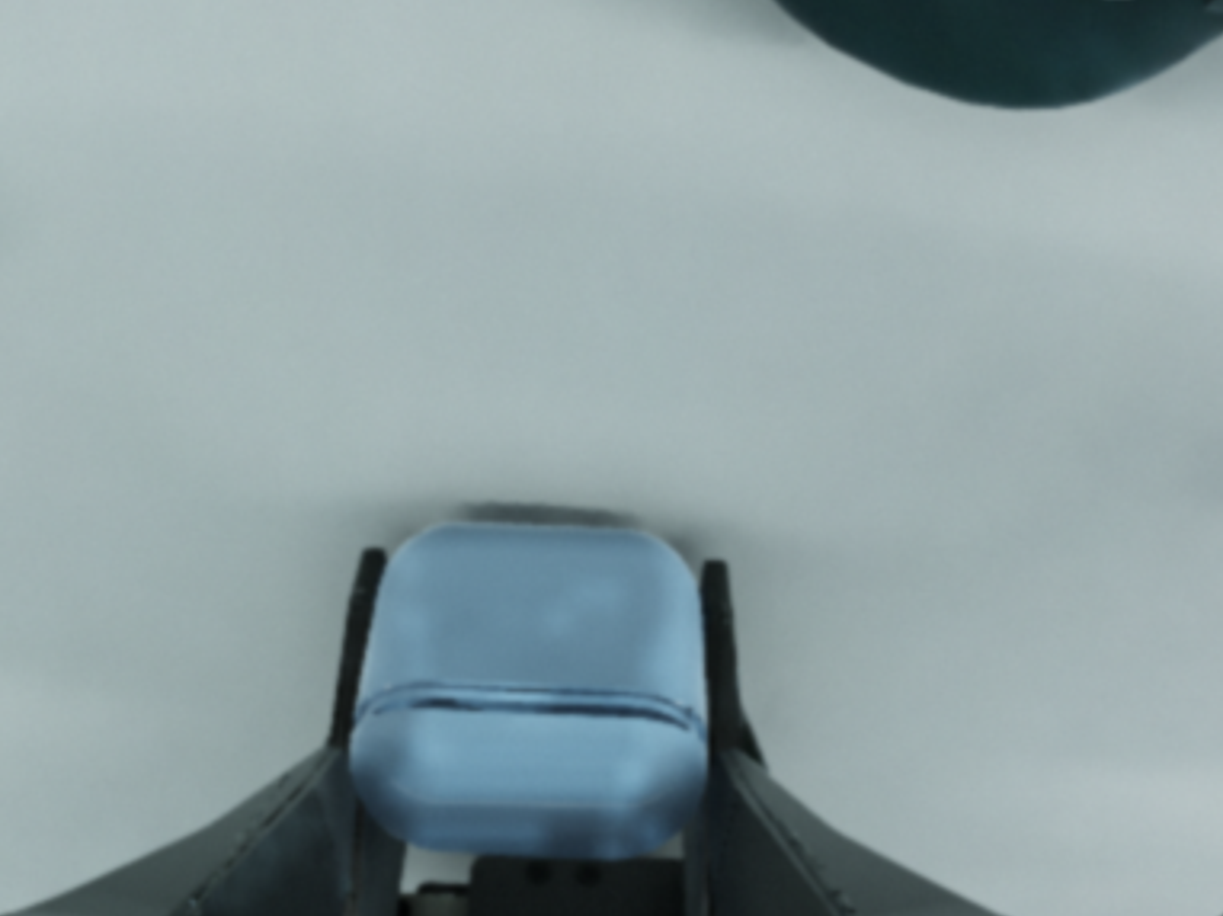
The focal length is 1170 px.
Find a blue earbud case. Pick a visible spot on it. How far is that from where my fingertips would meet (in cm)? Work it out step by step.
Where the fingertips would meet: pixel (525, 739), depth ~ 14.1 cm
Blue earbud case: pixel (440, 622), depth ~ 14.7 cm
Ahead = object depth - fingertip depth = 14.7 - 14.1 = 0.6 cm
Right of the fingertips ~ -1.1 cm
Down from the fingertips ~ -1.4 cm
Distance = sqrt(ahead**2 + right**2 + down**2) = sqrt(0.6**2 + (-1.1)**2 + (-1.4)**2) = 1.9 cm
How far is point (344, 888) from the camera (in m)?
0.138
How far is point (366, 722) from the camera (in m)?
0.140
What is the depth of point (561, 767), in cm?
13.5
